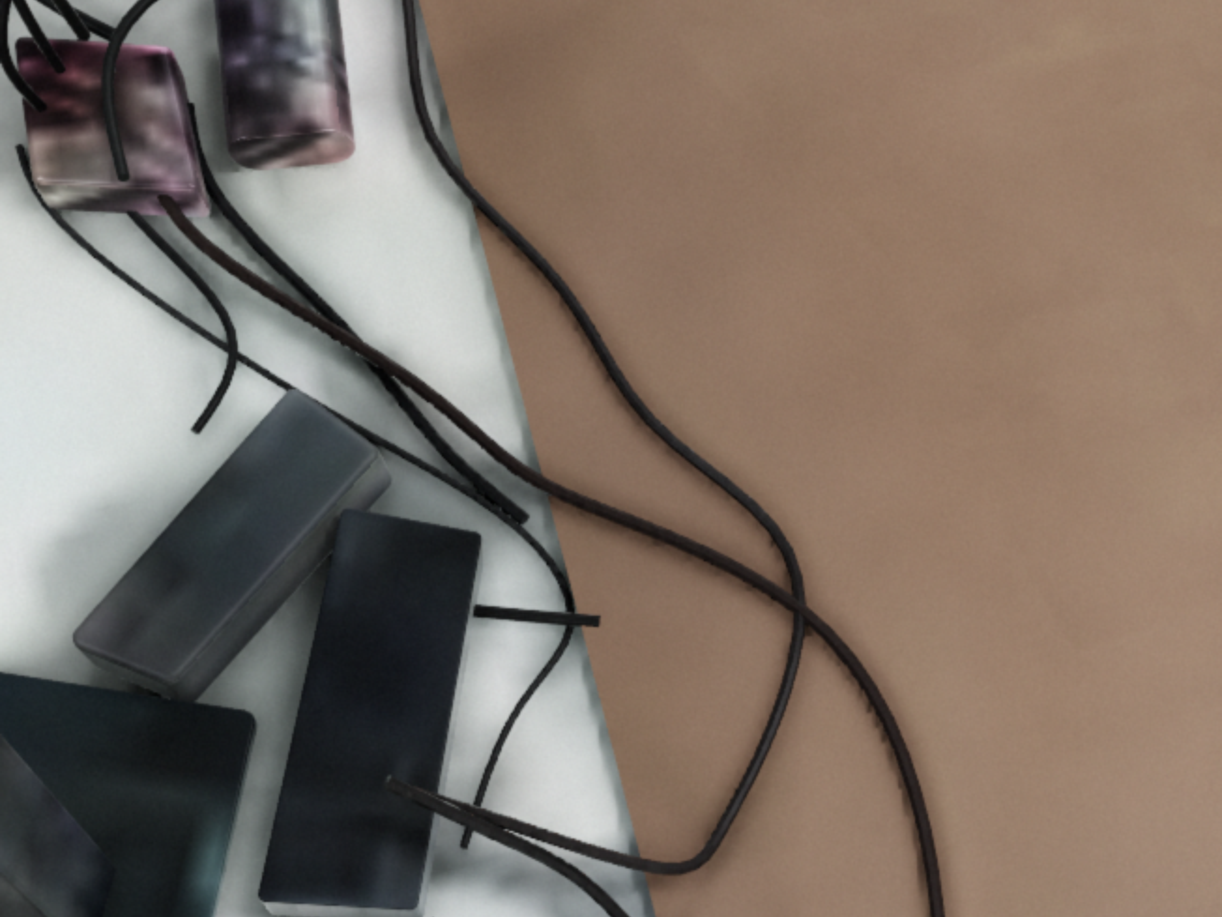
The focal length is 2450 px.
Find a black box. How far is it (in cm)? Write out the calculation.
Location: (377, 837)
Edges: (297, 708), (454, 738)
Size in the image = √((454 − 297)² + (738 − 708)²) = 160 px
Real size ≈ 5.9 cm
Distance from the camera = focal length × real size ÷ size in the image = 2450 × 5.9 ÷ 160 = 90.3 cm
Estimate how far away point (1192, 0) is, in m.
1.07
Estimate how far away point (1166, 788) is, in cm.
96.1
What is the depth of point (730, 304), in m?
1.00
